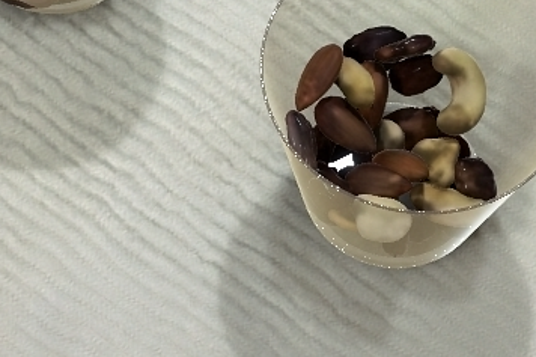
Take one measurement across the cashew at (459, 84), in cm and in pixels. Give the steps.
Physical size ≈ 2.5 cm
Endpoints: (457, 48), (463, 134)
Size in pixels = √((463 - 457)² + (134 - 48)²) = 86 px
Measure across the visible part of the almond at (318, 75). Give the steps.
Physical size ≈ 2.2 cm
Endpoints: (297, 111), (337, 45)
Size in pixels = √((337 - 297)² + (111 - 45)²) = 77 px
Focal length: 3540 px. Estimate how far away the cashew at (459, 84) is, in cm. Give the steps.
Distance = focal length · physical size / size in pixels = 3540 · 2.5 / 86 = 102.9 cm
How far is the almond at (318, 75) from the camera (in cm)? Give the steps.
Distance = focal length · physical size / size in pixels = 3540 · 2.2 / 77 = 101.1 cm
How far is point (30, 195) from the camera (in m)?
1.037
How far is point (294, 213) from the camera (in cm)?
104.3
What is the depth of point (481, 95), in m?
1.028
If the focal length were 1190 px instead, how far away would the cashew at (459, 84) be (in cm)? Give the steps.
Distance = focal length · physical size / size in pixels = 1190 · 2.5 / 86 = 34.6 cm
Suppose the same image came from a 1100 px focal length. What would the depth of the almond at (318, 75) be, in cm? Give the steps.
Distance = focal length · physical size / size in pixels = 1100 · 2.2 / 77 = 31.4 cm
